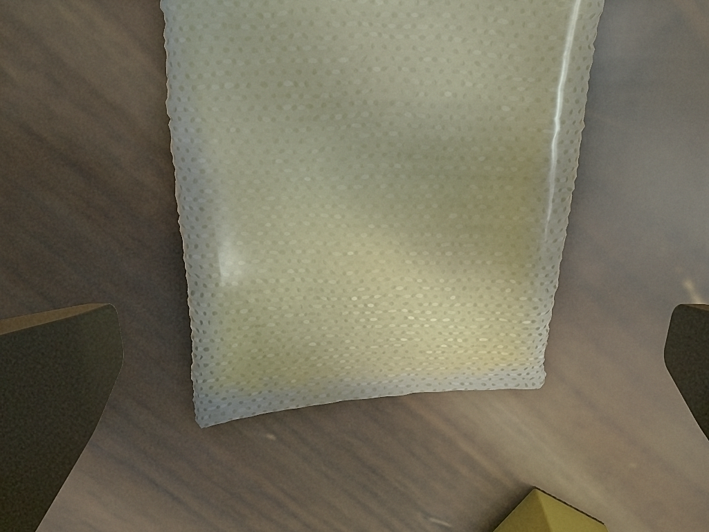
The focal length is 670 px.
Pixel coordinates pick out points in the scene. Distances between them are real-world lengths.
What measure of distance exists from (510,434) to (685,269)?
0.056 m

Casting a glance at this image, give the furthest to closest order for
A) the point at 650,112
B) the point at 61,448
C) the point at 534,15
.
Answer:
1. the point at 650,112
2. the point at 534,15
3. the point at 61,448

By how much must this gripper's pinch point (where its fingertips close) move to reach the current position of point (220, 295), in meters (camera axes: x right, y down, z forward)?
(-0.032, -0.004, 0.023)

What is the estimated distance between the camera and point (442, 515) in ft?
0.572

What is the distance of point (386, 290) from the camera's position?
0.134 m

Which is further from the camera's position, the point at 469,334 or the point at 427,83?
the point at 469,334

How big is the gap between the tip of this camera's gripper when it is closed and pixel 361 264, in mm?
28

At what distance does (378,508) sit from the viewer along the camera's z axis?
0.568 feet

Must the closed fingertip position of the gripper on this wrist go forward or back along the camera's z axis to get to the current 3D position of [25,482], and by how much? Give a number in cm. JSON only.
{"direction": "back", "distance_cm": 2.6}

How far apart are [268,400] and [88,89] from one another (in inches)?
2.87

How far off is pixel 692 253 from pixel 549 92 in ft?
0.184

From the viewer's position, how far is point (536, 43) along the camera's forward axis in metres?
0.114

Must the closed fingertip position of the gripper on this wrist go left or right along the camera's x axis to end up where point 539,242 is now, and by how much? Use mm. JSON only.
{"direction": "right", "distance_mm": 29}

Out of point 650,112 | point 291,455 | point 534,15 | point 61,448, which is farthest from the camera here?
point 291,455

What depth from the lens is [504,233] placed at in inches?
5.04

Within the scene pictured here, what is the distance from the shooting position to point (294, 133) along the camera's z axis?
0.396ft

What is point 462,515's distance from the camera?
0.174 metres

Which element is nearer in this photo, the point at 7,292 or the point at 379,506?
the point at 7,292

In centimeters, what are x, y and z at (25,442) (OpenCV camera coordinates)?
(-3.9, 2.1, 7.9)

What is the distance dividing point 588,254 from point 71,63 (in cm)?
11.2

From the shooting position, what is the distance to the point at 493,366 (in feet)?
0.484

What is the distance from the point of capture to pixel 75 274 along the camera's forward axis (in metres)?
0.145

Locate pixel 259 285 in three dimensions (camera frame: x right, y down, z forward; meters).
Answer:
(-0.019, 0.004, 0.131)

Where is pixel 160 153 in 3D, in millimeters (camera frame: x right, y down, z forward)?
(-39, -23, 134)

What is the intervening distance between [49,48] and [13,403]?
0.254 feet

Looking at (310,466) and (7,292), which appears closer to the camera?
(7,292)
